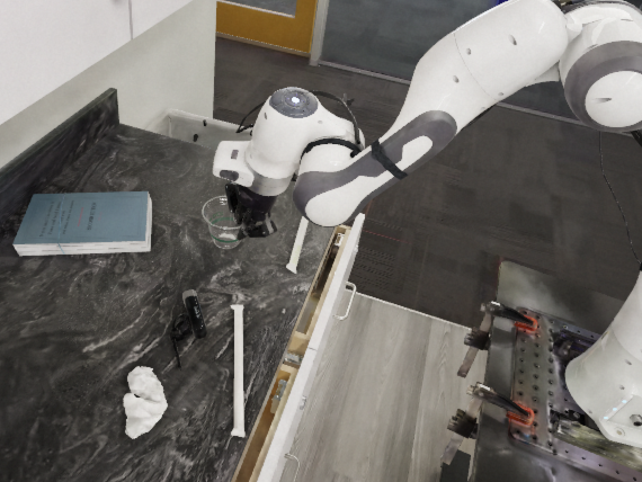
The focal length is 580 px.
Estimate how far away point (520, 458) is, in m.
0.908
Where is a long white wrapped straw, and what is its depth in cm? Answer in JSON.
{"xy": [238, 384], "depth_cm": 87.1}
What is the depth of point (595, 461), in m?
0.907
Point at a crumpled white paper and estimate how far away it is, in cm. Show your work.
Position in the image: (142, 383)
Opposite edges: (123, 403), (166, 400)
Span in the image = sqrt((166 - 123)^2 + (403 - 400)^2) = 43 px
Actual span: about 5.9 cm
Distance = focal length * actual span / span in the image = 580 * 5.9 / 43 = 79.6 cm
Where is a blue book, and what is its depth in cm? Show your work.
Position in the image: (101, 212)
Opposite edges: (20, 225), (151, 220)
Span in the image = sqrt((151 - 20)^2 + (225 - 220)^2) = 131 px
Actual span: about 24.1 cm
Distance = focal length * actual span / span in the image = 580 * 24.1 / 131 = 106.7 cm
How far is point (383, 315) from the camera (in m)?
2.149
